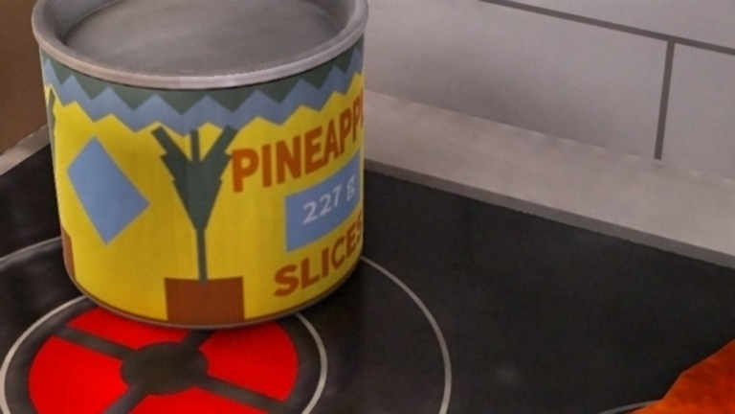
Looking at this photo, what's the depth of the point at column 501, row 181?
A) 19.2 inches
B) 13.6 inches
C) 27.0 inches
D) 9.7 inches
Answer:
B
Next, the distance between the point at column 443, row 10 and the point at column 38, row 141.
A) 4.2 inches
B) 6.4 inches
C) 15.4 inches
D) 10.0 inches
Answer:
A
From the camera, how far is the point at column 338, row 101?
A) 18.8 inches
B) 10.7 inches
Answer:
B
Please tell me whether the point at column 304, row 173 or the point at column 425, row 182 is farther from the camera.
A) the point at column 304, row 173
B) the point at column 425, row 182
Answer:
B
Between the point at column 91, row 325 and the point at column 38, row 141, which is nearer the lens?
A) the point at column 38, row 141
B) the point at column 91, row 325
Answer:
B
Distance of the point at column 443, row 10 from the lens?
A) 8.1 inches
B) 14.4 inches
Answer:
B
